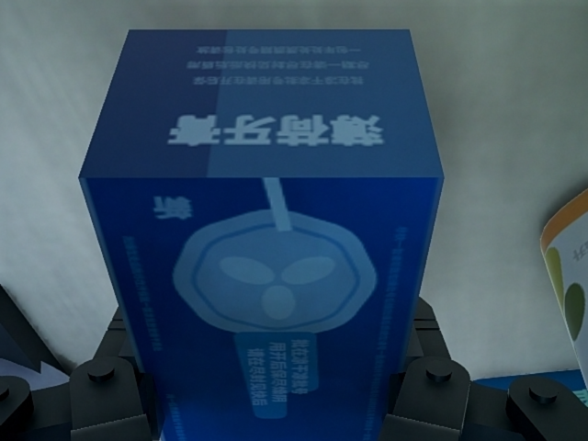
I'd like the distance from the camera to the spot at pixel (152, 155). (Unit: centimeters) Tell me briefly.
Approximately 10.1 cm.

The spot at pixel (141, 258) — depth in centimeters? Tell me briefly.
Close to 11.1 cm.

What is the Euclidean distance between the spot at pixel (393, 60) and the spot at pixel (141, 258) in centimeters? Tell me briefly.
Roughly 5.7 cm in a straight line.

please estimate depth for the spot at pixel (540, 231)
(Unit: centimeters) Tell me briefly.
24.5 cm from the camera.

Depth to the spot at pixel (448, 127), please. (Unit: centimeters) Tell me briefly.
Estimated at 21.1 cm.

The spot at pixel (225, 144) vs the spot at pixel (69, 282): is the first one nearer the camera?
yes

